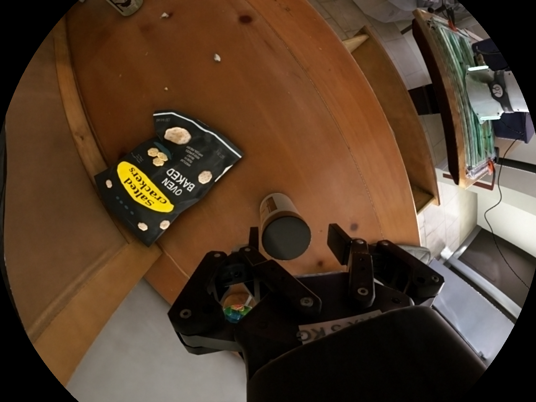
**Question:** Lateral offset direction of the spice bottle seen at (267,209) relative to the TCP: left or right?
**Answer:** left

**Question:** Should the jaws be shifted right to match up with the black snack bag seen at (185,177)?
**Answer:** no

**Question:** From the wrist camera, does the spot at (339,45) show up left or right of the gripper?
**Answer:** right

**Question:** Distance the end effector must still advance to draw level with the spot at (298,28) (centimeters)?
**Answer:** 8 cm

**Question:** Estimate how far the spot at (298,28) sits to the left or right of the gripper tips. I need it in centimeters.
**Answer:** right: 2 cm

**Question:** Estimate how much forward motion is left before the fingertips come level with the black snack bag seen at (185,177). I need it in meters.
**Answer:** 0.05 m

